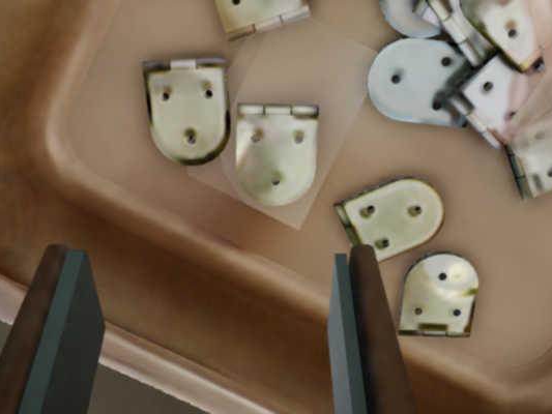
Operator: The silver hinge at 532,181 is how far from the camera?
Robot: 11.0 inches
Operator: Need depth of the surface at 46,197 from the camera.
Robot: 10.9 inches
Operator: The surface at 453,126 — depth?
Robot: 10.9 inches
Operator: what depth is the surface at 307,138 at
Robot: 10.6 inches
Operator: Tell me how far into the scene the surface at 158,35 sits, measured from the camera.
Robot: 10.3 inches
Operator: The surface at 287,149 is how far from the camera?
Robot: 10.7 inches
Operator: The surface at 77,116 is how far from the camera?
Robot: 10.8 inches
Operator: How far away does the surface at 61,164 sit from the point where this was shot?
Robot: 11.1 inches
